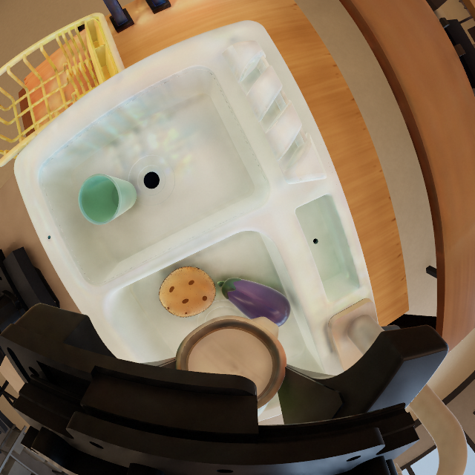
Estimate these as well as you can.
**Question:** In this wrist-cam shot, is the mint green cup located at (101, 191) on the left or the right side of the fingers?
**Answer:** left

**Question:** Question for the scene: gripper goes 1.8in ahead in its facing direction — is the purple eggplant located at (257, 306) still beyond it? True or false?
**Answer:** True.

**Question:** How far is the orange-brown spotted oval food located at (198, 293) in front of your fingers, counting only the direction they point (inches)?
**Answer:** 3.1

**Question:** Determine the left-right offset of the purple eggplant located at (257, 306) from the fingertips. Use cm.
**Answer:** 2.5 to the right

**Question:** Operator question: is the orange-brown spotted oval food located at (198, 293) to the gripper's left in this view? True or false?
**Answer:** True.

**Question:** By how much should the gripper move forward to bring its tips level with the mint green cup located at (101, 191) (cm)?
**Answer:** 8.9

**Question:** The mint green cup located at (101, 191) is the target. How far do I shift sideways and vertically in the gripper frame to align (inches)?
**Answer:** 4.8 to the left; 4.1 up

